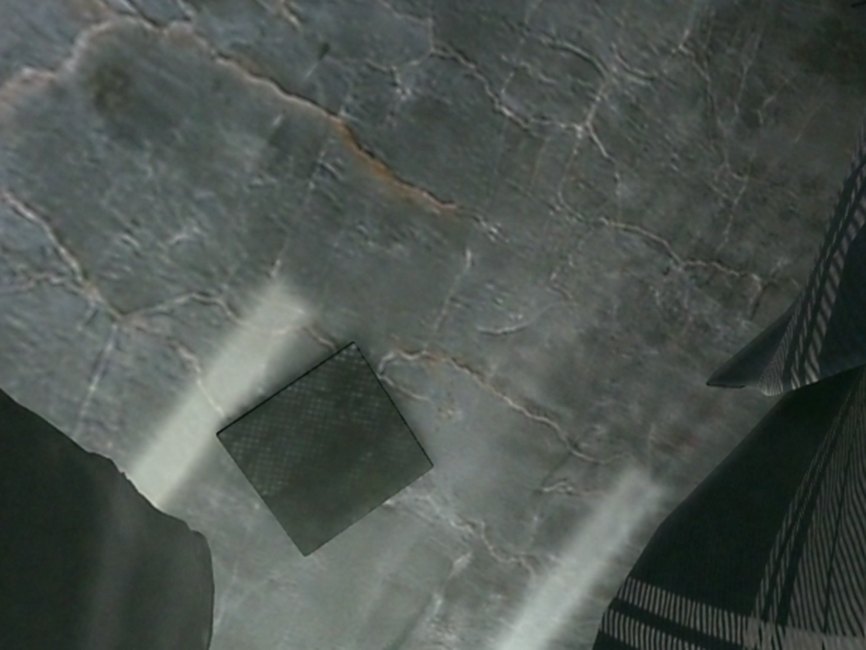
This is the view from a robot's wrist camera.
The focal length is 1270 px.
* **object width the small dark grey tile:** 0.04 m
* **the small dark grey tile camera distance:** 0.29 m
